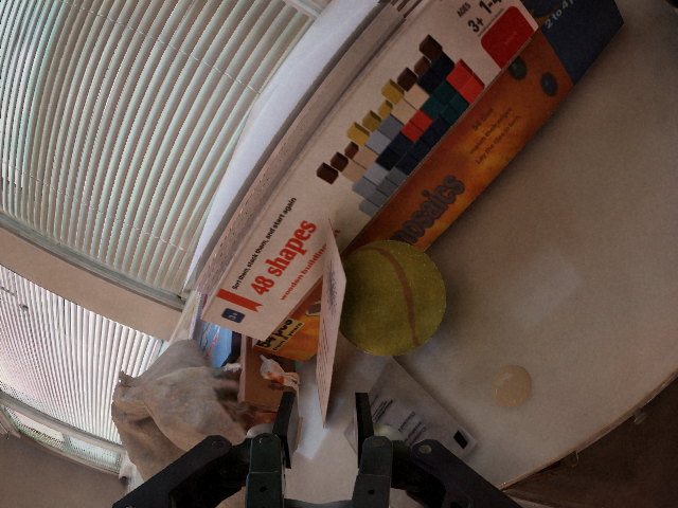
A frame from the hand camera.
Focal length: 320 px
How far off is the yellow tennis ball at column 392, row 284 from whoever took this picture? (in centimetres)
14.1 centimetres.
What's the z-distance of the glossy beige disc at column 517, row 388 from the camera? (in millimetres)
111 millimetres.
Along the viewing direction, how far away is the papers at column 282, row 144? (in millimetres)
145 millimetres.
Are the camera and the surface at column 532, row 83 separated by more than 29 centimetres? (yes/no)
No.
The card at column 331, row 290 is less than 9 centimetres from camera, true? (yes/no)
No.
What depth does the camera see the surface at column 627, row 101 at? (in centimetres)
10.6 centimetres.
